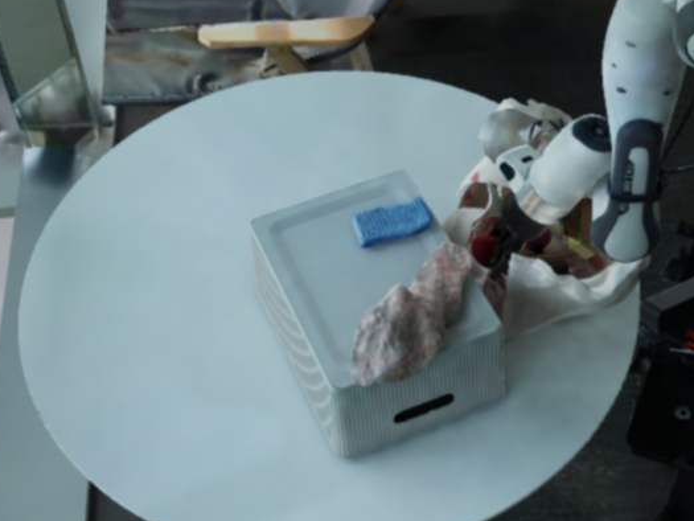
Checking the spot at (142, 25) against the pinkish-grey crumpled cloth at pixel (418, 321), the farther from the camera turns out to be the spot at (142, 25).
In the comparison between the spot at (469, 355) and the spot at (286, 87), the closer to the camera is the spot at (469, 355).
From the look of it, the blue rectangular slab at pixel (403, 222) is 2.03m from the camera.
